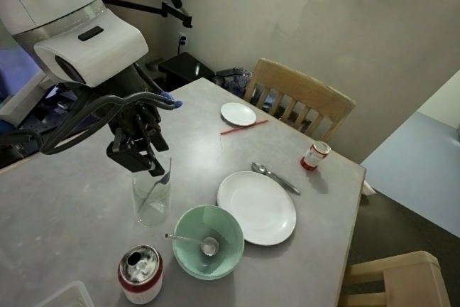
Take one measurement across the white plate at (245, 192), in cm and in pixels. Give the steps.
Physical span ≈ 20.8 cm
Edge pixels: (231, 174), (285, 240)
Span in pixels = √((285 - 231)² + (240 - 174)²) = 85 px
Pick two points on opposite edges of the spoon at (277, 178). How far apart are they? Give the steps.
Physical span ≈ 16.4 cm
Edge pixels: (251, 162), (300, 192)
Span in pixels = √((300 - 251)² + (192 - 162)²) = 57 px
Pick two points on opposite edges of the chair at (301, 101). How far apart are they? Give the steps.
Physical span ≈ 40.9 cm
Edge pixels: (252, 74), (341, 123)
Span in pixels = √((341 - 252)² + (123 - 74)²) = 102 px
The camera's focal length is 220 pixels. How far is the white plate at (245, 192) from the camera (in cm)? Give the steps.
Distance = focal length · physical span / span in pixels = 220 · 20.8 / 85 = 53.8 cm
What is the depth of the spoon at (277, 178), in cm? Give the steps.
Distance = focal length · physical span / span in pixels = 220 · 16.4 / 57 = 63.3 cm
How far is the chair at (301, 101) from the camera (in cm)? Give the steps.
Distance = focal length · physical span / span in pixels = 220 · 40.9 / 102 = 88.2 cm
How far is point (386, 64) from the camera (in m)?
1.30
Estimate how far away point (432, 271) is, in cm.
39.6
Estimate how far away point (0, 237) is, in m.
0.41
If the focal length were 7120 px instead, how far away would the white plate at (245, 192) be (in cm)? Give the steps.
Distance = focal length · physical span / span in pixels = 7120 · 20.8 / 85 = 1742.3 cm
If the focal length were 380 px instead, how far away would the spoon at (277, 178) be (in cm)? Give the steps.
Distance = focal length · physical span / span in pixels = 380 · 16.4 / 57 = 109.3 cm
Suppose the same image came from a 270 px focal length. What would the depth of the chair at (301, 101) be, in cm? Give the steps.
Distance = focal length · physical span / span in pixels = 270 · 40.9 / 102 = 108.3 cm
